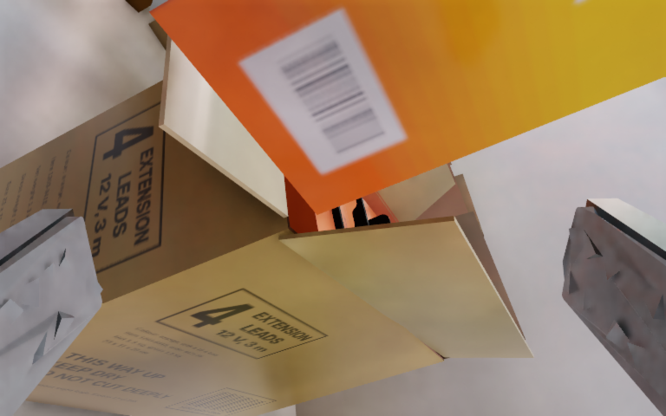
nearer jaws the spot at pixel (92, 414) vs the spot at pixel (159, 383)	the spot at pixel (159, 383)
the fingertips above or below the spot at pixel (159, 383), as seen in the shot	above
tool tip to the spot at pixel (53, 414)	277mm
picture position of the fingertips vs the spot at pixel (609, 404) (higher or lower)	higher
